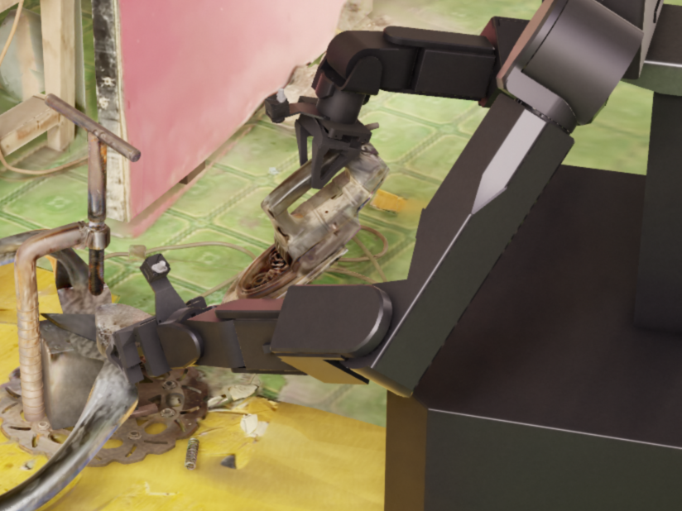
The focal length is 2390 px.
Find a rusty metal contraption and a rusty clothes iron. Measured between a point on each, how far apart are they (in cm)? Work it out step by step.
Rusty metal contraption: pixel (55, 375), depth ≈ 306.5 cm
Rusty clothes iron: pixel (334, 212), depth ≈ 318.9 cm
Gap in the image plane ≈ 41.8 cm
Depth gap = 318.9 − 306.5 = 12.4 cm
Straight-line distance = √(gap in the image plane² + depth gap²) = √(41.8² + 12.4²) = 43.6 cm
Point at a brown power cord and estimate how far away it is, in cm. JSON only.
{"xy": [137, 250], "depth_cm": 348.6}
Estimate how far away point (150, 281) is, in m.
2.895
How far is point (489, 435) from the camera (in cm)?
272.3
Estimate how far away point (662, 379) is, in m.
2.775
